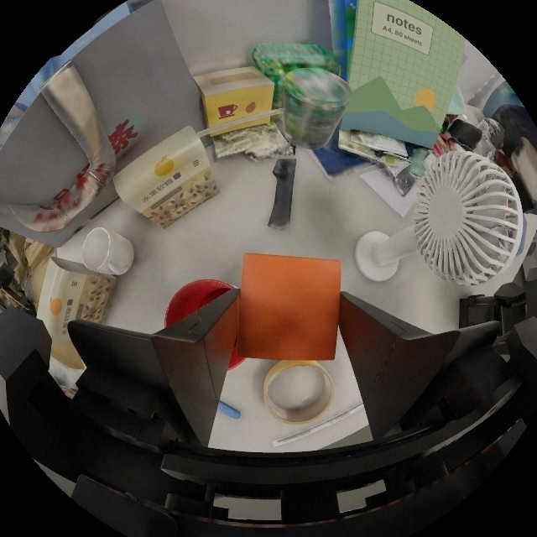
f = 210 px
hand lateral shift for the yellow small box at pixel <227, 87> ... left by 6.1 centimeters
hand lateral shift for the yellow tape roll at pixel <294, 415> ... right by 2.5 centimeters
hand lateral shift for the clear jar at pixel <314, 134> ... right by 5.6 centimeters
